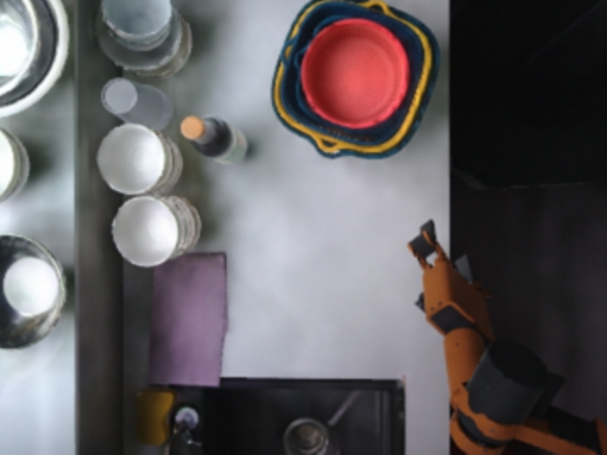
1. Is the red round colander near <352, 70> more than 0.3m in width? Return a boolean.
false
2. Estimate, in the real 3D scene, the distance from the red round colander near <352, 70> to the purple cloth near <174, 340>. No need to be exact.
~0.59m
